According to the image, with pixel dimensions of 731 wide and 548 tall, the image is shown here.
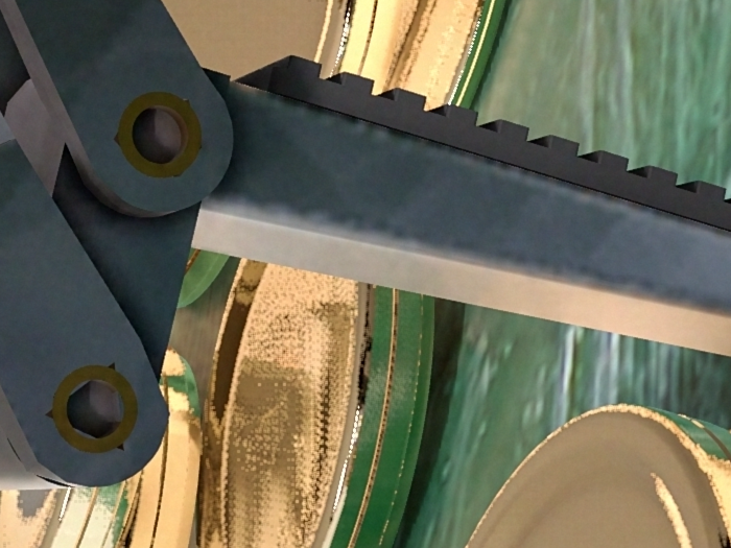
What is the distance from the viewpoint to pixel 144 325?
203 mm

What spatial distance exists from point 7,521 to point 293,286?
75mm

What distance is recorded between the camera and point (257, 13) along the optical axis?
0.45m

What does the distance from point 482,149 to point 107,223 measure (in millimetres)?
30

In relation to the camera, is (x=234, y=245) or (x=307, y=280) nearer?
(x=234, y=245)

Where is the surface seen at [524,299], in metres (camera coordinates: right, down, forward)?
(0.012, 0.002, 0.227)

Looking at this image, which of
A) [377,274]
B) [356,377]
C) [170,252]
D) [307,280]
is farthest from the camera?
[307,280]

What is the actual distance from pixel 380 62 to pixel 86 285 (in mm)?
241

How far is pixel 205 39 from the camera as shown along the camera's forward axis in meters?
0.46

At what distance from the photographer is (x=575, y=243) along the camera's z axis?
0.708 ft

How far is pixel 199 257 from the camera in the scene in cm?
50.4

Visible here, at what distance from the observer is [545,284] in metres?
0.22

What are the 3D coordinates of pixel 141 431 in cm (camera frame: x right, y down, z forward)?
(-1.5, 1.1, 19.8)

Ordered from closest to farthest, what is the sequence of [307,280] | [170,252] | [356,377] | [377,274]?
[170,252] < [377,274] < [356,377] < [307,280]

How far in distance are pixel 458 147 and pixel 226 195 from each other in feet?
0.06

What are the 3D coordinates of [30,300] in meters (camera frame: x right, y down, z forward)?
(-0.022, 0.002, 0.196)

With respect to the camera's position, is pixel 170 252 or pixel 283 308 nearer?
pixel 170 252

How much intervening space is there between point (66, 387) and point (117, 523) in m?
0.24

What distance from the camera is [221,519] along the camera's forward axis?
44.1 centimetres

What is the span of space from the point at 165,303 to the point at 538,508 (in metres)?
0.10

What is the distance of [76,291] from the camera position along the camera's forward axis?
197mm

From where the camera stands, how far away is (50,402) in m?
0.20

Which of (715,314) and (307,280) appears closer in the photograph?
(715,314)
